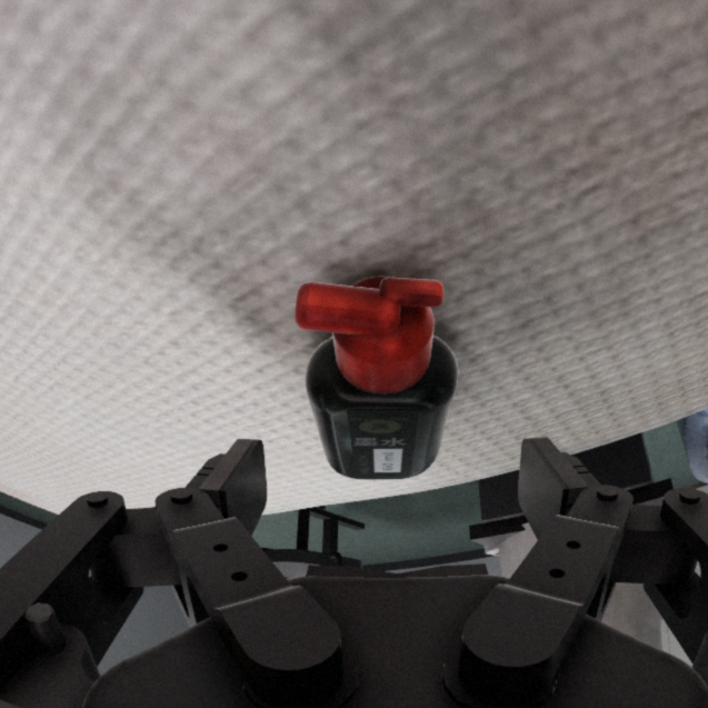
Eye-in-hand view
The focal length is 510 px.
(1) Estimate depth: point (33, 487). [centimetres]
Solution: About 40.0 centimetres
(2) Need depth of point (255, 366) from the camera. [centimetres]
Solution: About 19.4 centimetres
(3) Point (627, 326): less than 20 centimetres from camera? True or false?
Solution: True
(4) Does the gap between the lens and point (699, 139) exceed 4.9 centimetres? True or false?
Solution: True
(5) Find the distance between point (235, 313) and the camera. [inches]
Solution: About 6.6 inches
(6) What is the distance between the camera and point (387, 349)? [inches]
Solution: About 5.2 inches
